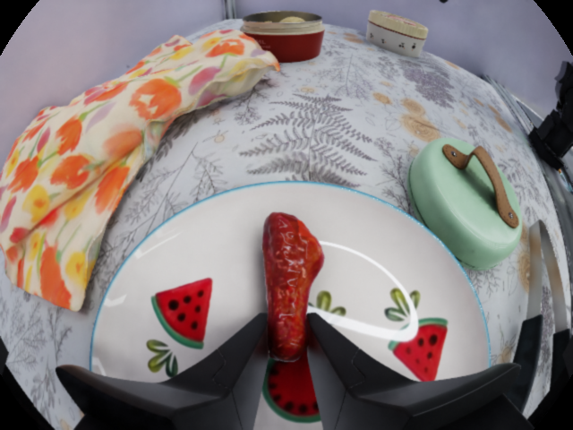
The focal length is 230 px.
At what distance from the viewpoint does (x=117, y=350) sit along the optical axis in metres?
0.078

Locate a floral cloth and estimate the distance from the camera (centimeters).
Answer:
(94, 138), 12.2 centimeters

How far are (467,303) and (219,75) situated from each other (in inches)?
9.22

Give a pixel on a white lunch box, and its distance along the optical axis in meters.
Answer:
(394, 38), 0.277 meters

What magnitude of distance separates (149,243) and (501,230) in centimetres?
21.4

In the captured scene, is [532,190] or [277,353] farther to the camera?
[532,190]

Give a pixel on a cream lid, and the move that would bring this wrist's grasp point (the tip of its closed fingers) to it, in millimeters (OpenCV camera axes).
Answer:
[385, 21], offset (171, -379, 170)

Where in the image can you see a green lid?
(458,211)

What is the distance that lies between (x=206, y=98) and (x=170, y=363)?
0.193 metres

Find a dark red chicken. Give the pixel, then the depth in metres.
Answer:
[285, 302], 0.081 metres

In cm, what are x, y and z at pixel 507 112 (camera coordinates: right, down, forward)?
(41.7, -19.4, 24.7)

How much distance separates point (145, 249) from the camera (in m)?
0.099

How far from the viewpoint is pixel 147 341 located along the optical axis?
0.087m

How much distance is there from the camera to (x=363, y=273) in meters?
0.108

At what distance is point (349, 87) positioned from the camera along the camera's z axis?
8.49 inches

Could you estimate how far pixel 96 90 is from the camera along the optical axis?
8.48 inches

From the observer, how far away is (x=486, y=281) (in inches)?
4.28

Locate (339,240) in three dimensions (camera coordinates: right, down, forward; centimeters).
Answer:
(2.8, 1.3, 11.6)

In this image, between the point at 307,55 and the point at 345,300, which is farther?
the point at 307,55

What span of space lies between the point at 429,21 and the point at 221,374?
680 mm

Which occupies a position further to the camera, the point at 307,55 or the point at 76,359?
the point at 307,55

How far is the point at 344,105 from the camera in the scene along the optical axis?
7.70 inches
